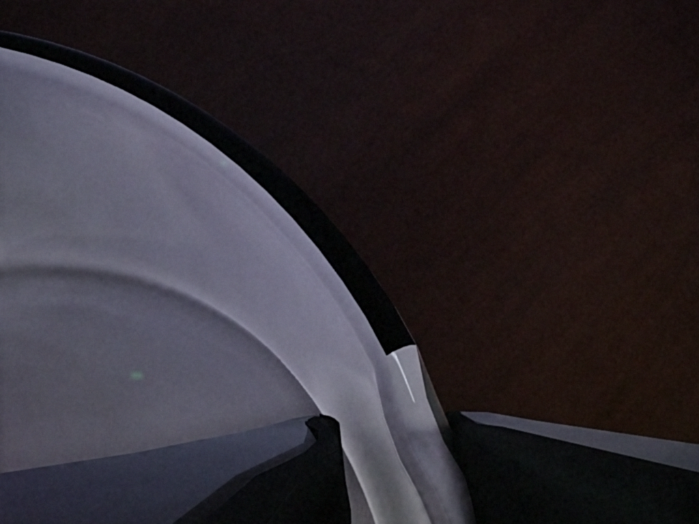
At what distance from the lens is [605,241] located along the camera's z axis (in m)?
0.16

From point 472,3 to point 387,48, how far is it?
23mm

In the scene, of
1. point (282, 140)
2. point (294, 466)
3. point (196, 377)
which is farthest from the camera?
point (282, 140)

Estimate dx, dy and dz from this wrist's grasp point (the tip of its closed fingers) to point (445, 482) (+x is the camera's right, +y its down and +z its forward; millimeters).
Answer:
(2, -6, -23)

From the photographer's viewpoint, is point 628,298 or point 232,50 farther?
point 232,50

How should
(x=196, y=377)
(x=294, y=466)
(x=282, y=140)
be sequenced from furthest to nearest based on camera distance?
(x=282, y=140), (x=196, y=377), (x=294, y=466)

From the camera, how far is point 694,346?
148mm

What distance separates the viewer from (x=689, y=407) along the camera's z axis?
0.471 ft

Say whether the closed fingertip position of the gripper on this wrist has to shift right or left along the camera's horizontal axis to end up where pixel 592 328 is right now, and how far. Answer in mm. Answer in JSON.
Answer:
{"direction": "right", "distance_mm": 41}

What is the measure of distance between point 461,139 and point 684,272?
2.01 inches

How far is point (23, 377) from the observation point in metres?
0.11

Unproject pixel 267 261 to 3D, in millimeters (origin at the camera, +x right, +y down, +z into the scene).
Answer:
(-7, 0, 71)

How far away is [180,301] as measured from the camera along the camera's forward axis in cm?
10.5

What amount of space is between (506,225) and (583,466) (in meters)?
0.13

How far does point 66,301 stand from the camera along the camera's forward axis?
4.28 inches

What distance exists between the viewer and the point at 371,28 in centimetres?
18.3

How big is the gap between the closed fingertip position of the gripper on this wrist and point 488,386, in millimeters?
76

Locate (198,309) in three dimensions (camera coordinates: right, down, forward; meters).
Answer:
(-0.019, 0.006, 0.104)

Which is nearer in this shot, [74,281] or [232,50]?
[74,281]

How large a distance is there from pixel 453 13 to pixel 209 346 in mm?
112

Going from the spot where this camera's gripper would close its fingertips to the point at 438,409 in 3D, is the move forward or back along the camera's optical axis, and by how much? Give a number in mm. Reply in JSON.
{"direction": "back", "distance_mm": 18}

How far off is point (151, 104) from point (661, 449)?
0.149 ft

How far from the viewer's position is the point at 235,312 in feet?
0.28

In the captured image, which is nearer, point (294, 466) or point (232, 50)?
point (294, 466)

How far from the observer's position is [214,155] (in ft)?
0.20

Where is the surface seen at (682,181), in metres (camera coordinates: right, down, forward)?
(0.067, -0.016, 0.162)

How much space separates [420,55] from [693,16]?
0.200 feet
